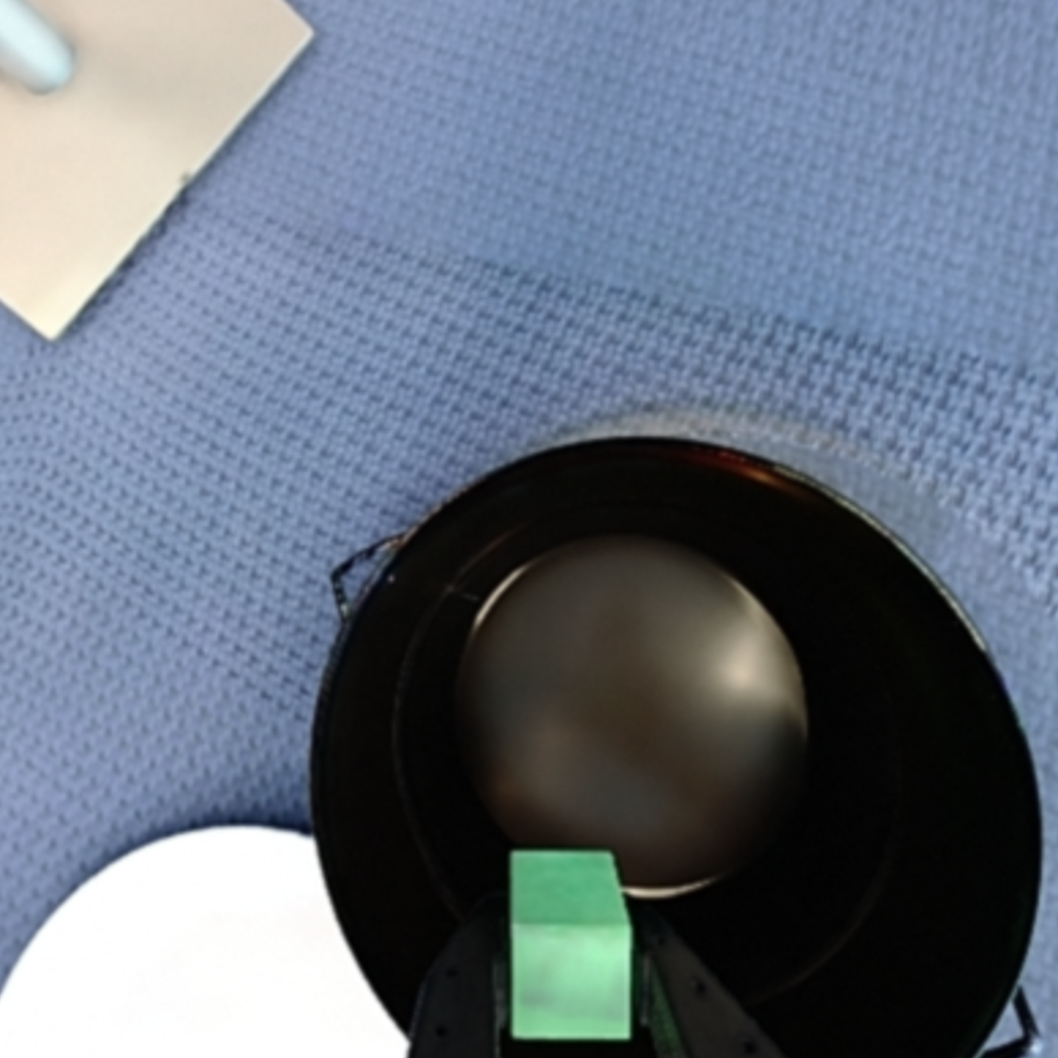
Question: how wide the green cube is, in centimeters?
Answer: about 2.0 centimeters

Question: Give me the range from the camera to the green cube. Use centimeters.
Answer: about 9.8 centimeters

